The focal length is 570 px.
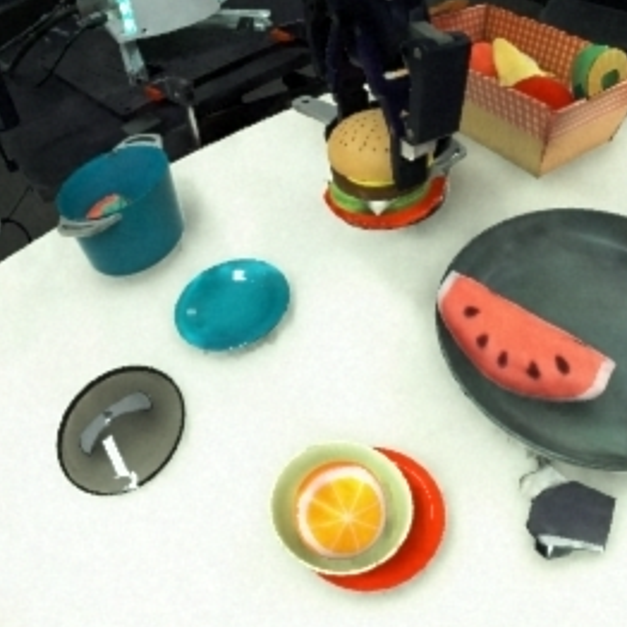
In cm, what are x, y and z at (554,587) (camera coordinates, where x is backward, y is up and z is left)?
(-28.5, -16.4, -13.5)

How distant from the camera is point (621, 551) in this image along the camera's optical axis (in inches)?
11.37

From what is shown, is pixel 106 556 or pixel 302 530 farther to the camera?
pixel 106 556

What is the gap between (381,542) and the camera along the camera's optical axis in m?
0.32

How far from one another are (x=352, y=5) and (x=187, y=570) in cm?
34.6

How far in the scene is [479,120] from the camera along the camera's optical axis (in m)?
0.56

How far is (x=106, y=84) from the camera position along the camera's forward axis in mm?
747

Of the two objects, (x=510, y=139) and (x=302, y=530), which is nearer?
(x=302, y=530)

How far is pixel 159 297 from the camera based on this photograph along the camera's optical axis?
50.5 cm

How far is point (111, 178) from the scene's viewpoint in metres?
0.56

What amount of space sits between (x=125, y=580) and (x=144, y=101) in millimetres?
561

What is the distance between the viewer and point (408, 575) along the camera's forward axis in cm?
29.9

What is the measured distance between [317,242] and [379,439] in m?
0.21

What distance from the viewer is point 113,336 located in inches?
19.02

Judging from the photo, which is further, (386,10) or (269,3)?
(269,3)

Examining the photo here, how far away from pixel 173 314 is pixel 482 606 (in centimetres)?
33.8

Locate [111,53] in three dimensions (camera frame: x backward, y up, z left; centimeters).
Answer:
(-84.8, 42.3, 35.6)
